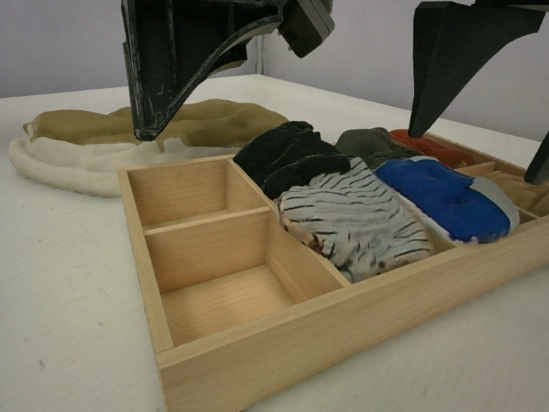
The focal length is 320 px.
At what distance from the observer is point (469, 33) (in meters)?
0.195

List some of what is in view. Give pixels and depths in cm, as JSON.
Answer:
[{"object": "black rolled underwear", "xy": [295, 149], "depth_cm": 21.9}, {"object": "wooden compartment box", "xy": [209, 326], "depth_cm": 17.1}]

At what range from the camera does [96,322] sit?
0.573 ft

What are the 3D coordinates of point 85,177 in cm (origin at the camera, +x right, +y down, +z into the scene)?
(-16.7, -2.5, 27.9)

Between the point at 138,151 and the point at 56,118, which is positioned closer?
the point at 138,151

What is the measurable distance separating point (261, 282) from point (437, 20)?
18.8cm

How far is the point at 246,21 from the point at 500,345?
0.853 ft

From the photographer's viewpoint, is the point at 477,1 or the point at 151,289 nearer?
the point at 151,289

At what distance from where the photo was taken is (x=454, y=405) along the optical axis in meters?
0.148

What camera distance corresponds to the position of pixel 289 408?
14.3 centimetres

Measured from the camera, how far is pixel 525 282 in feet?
0.732

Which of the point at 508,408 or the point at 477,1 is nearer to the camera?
the point at 508,408

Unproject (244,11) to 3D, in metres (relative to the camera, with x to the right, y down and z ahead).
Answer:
(-0.020, -0.131, 0.214)

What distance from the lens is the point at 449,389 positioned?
0.154 meters

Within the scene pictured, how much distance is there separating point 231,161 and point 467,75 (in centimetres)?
17.3

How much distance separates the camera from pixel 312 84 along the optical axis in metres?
0.847

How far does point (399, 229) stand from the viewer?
16.5 centimetres

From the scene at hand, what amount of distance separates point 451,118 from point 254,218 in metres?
0.597
